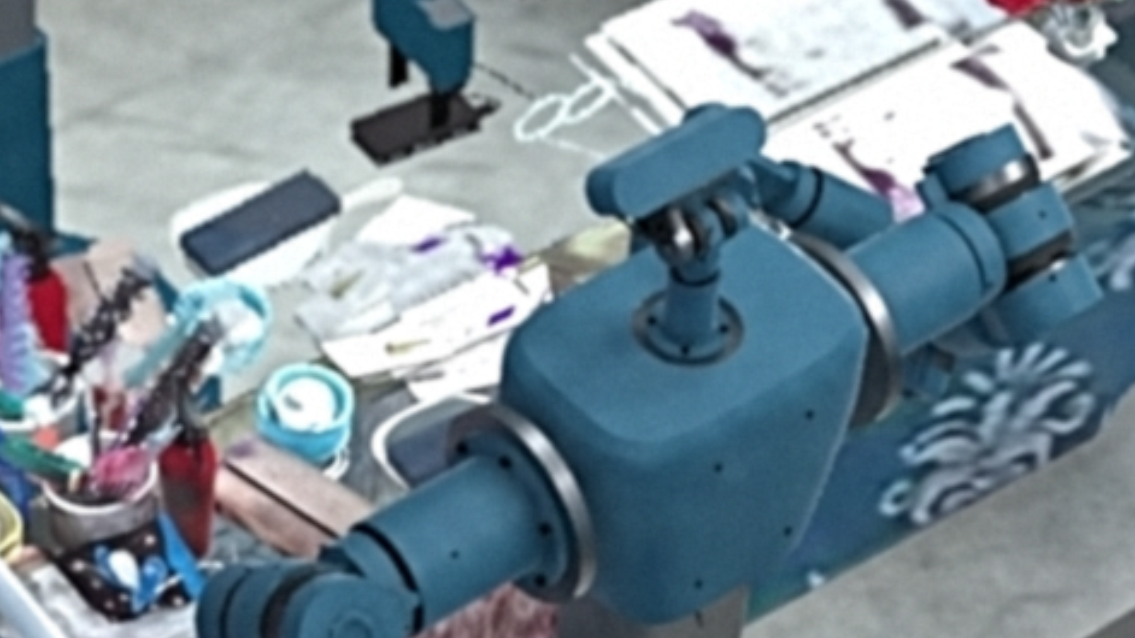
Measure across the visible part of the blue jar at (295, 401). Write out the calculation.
Actual size ~ 10.2 cm
Edge pixels: (262, 381), (349, 434)
Apparent size = sqrt((349 - 262)**2 + (434 - 381)**2) = 102 px
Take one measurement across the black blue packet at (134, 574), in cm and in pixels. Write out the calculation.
Actual size ~ 10.9 cm
Edge pixels: (79, 594), (189, 555)
Apparent size = sqrt((189 - 79)**2 + (594 - 555)**2) = 117 px
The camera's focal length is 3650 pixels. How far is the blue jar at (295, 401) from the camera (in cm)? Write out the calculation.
Depth = focal length * actual size / apparent size = 3650 * 10.2 / 102 = 365.0 cm
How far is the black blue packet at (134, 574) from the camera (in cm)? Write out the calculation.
Depth = focal length * actual size / apparent size = 3650 * 10.9 / 117 = 340.0 cm
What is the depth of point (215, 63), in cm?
334.7
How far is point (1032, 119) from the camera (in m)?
4.024
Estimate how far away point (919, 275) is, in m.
3.121
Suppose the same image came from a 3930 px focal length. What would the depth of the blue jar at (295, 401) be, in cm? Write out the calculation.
Depth = focal length * actual size / apparent size = 3930 * 10.2 / 102 = 393.0 cm
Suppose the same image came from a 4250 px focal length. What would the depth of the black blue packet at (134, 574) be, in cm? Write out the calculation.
Depth = focal length * actual size / apparent size = 4250 * 10.9 / 117 = 395.9 cm
